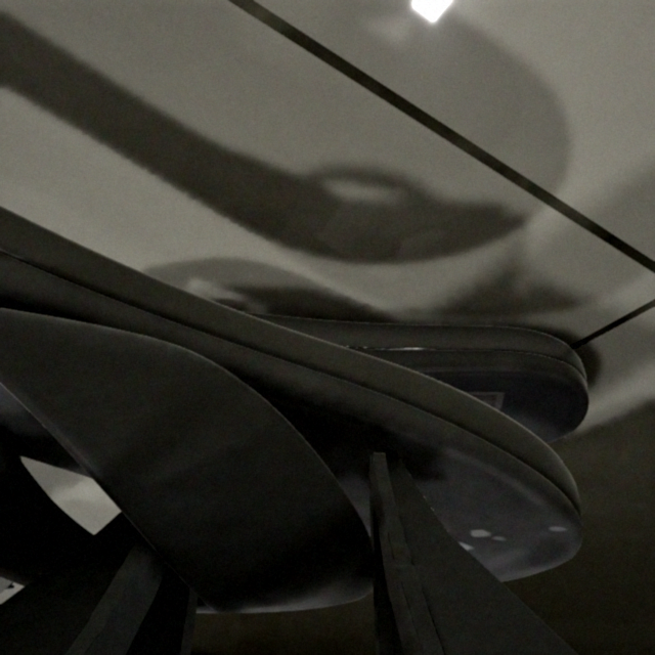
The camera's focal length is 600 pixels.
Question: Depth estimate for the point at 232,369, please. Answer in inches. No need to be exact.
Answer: 5in or so.

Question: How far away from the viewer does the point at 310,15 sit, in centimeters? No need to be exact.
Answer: The camera is 16cm from the point at 310,15.

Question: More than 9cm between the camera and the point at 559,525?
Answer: yes

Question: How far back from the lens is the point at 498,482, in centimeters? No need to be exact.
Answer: It's about 14cm away.

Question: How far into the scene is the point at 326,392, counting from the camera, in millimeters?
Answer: Looks like 130mm.

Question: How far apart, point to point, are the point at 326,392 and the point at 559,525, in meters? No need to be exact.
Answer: About 0.08m apart.

